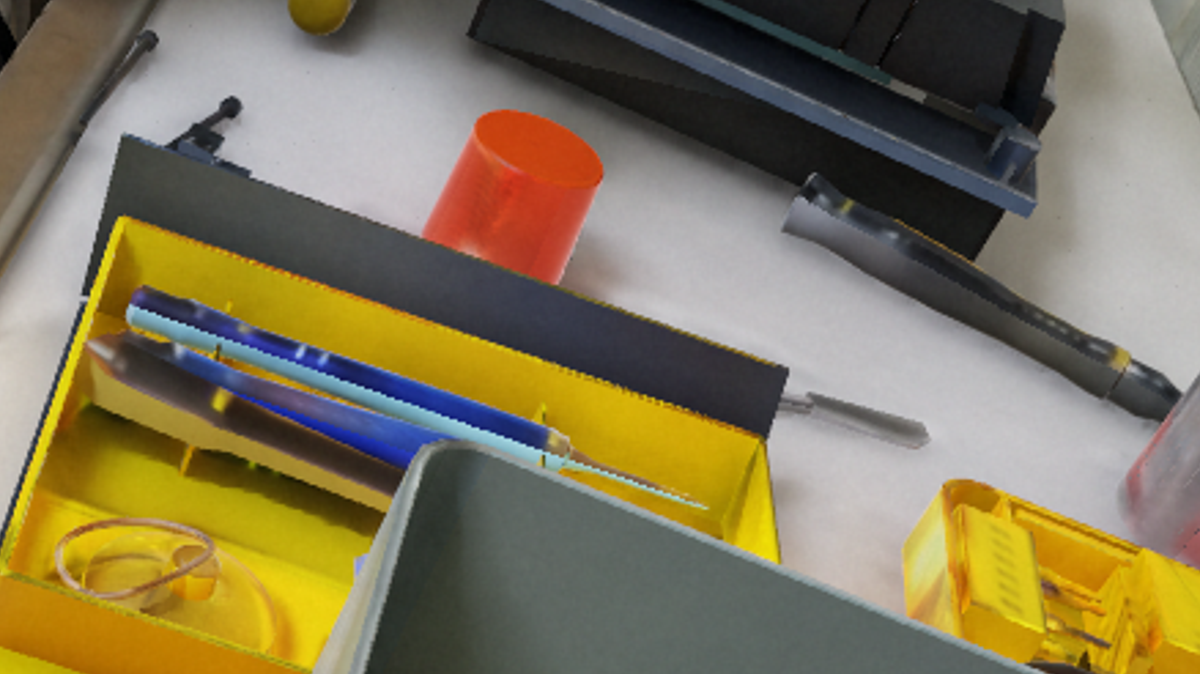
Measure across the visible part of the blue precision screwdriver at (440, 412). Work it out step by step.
Real size ≈ 12.6 cm
Edges: (128, 301), (706, 508)
Size in pixels = sqrt((706 - 128)^2 + (508 - 301)^2) = 614 px
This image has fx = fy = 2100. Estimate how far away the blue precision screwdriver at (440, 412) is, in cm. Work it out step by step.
Distance = focal length * real size / size in pixels = 2100 * 12.6 / 614 = 43.1 cm
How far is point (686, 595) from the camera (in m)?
0.26
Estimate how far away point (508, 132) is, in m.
0.50
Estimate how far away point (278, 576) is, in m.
0.39
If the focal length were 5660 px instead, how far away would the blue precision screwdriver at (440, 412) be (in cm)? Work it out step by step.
Distance = focal length * real size / size in pixels = 5660 * 12.6 / 614 = 116.1 cm
